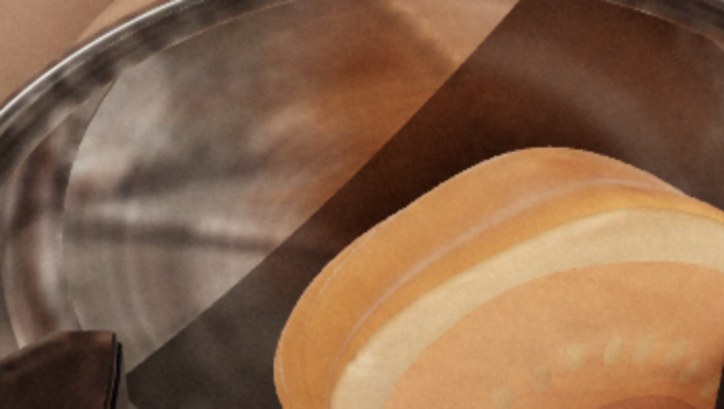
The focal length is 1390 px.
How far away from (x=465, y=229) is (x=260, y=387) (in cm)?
5.2

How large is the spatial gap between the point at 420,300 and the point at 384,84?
3.5 cm

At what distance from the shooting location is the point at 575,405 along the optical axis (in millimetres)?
120

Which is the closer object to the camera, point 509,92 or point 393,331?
point 393,331

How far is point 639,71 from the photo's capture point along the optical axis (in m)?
0.136

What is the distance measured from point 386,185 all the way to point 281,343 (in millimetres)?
24

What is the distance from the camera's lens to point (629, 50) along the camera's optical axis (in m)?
0.135

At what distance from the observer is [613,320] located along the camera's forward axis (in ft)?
0.379

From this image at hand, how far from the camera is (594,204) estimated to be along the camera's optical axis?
0.109 metres

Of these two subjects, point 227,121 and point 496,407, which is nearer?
point 496,407

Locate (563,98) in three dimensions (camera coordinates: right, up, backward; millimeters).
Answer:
(20, 10, -138)

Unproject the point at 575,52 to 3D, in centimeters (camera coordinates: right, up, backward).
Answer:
(2.1, 1.5, -13.5)

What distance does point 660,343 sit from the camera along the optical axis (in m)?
0.119

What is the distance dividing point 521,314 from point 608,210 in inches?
0.43

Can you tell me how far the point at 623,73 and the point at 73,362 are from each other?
59 millimetres

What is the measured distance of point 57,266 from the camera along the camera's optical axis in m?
0.149

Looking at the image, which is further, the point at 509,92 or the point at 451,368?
the point at 509,92

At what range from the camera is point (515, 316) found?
11.2 centimetres

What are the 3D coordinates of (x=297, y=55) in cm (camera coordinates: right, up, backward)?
(-0.6, 1.4, -13.4)

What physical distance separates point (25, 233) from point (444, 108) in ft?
0.150

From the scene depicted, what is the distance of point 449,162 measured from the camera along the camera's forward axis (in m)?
0.142
